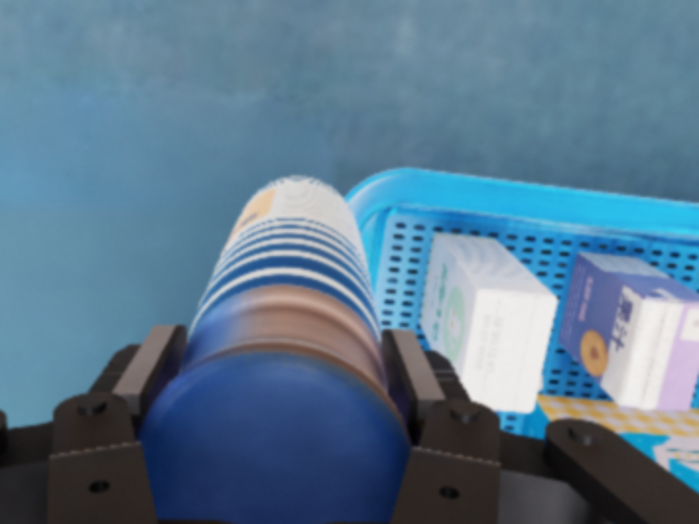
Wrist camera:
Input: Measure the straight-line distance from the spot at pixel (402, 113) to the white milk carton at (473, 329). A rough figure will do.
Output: Around 15 cm.
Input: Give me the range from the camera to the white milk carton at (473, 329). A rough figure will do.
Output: Looks like 34 cm.
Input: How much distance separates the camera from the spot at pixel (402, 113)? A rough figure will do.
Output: Estimated at 41 cm.
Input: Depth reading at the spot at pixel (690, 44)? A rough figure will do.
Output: Looks like 42 cm.
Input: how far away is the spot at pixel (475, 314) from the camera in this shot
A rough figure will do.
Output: Around 34 cm.
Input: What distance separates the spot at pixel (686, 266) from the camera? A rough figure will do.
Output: Somewhere near 46 cm.
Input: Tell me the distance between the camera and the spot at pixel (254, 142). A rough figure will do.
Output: 41 cm.
